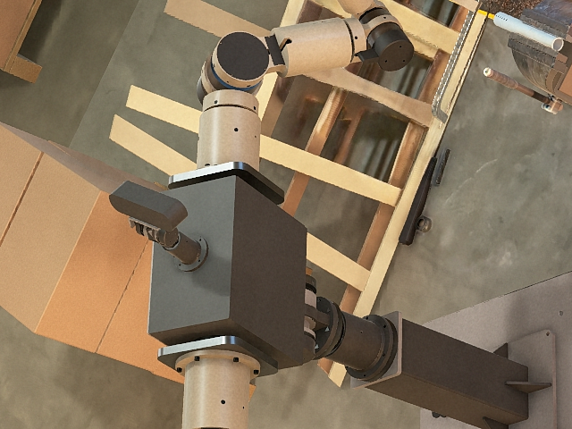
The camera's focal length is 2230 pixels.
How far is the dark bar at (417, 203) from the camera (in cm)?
573.4
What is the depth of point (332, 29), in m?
4.311
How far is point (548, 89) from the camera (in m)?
4.059
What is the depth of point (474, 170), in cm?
551.4
